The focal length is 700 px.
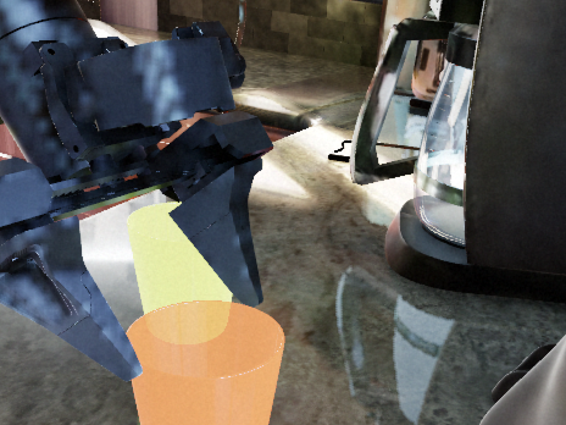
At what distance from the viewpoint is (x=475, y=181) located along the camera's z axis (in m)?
0.570

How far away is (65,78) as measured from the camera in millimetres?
326

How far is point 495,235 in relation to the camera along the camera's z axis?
0.582 metres

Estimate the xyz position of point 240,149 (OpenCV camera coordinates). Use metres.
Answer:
(-0.021, -0.032, 0.387)

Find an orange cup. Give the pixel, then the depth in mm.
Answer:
(192, 413), 325 mm

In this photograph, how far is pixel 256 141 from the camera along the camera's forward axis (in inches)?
15.73

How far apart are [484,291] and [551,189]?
0.106 m

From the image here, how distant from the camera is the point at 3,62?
33.8 cm

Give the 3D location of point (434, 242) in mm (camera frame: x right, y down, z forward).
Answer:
(141, 27, 641)

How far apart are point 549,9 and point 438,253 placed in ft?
0.716

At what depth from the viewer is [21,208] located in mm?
285

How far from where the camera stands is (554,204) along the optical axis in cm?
56.6

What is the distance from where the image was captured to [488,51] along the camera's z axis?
1.760ft
